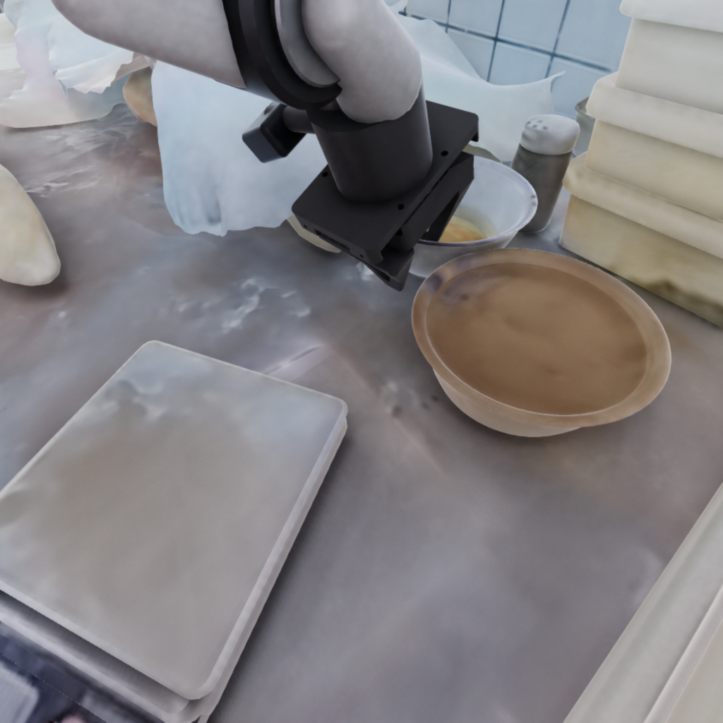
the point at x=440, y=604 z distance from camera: 0.21 m
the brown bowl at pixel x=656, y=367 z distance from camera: 0.23 m
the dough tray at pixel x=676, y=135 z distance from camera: 0.27 m
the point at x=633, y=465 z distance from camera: 0.25 m
